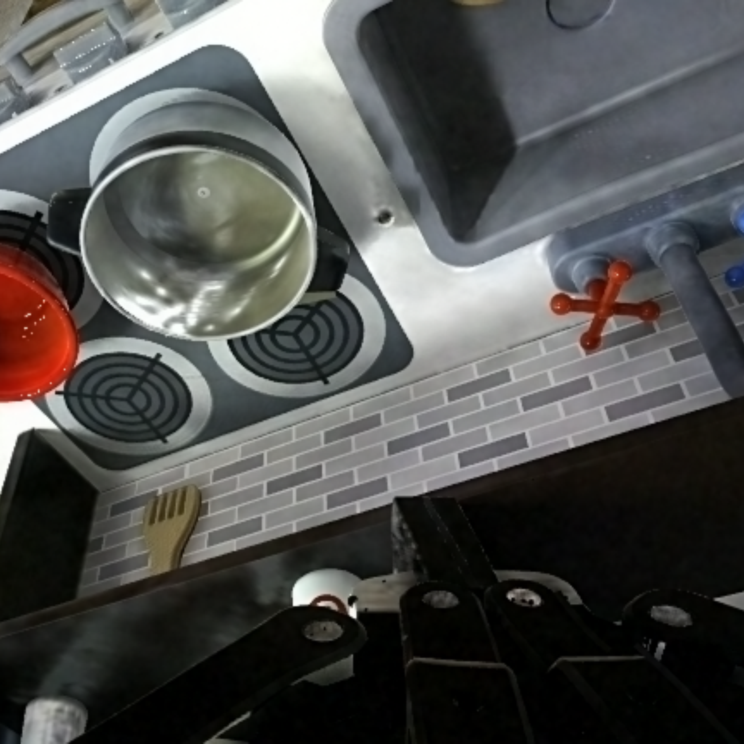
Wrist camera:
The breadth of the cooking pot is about 13.2 cm.
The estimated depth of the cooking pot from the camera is 53.9 cm.
